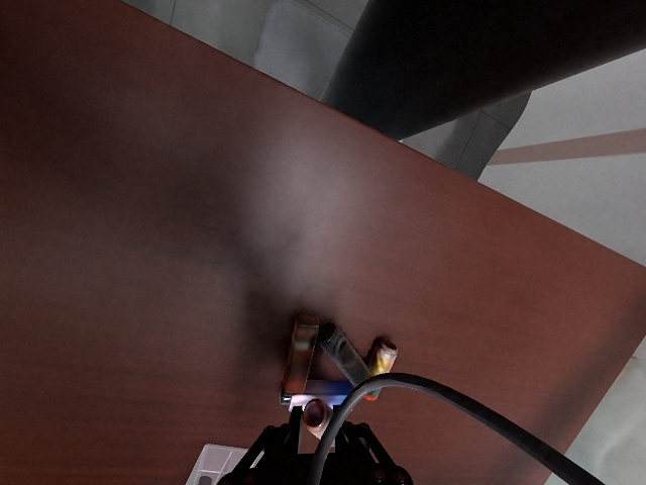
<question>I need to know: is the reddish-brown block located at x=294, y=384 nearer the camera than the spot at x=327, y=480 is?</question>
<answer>No</answer>
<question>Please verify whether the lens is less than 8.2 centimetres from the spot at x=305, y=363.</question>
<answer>No</answer>
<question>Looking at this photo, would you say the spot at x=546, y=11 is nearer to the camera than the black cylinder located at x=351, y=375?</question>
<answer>Yes</answer>
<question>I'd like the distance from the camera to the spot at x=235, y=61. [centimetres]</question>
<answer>15.2</answer>
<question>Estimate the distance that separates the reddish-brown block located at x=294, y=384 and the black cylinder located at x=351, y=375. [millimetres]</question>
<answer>55</answer>
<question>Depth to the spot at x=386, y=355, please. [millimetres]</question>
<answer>218</answer>
